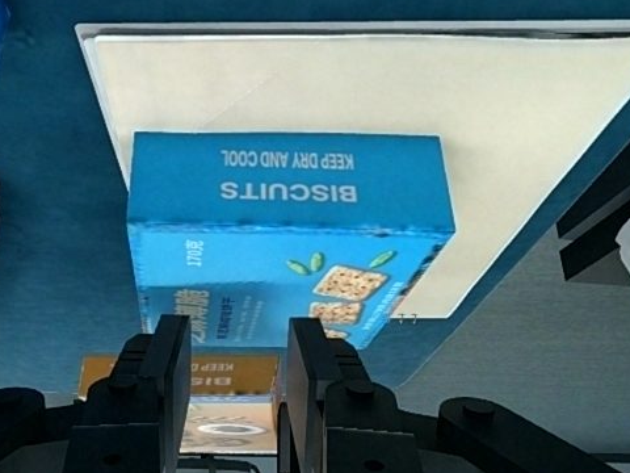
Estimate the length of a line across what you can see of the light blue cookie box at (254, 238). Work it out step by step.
Real span ≈ 13.5 cm
Opposite edges: (128, 237), (447, 242)
Apparent span = √((447 - 128)² + (242 - 237)²) = 319 px
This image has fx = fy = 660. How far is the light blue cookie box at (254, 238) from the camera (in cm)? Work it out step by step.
Distance from the camera = focal length × real span / apparent span = 660 × 13.5 / 319 = 27.9 cm
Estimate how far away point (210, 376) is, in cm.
29.1
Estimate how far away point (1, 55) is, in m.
0.258
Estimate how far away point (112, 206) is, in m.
0.367
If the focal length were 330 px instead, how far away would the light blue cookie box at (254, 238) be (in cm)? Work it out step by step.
Distance from the camera = focal length × real span / apparent span = 330 × 13.5 / 319 = 14.0 cm
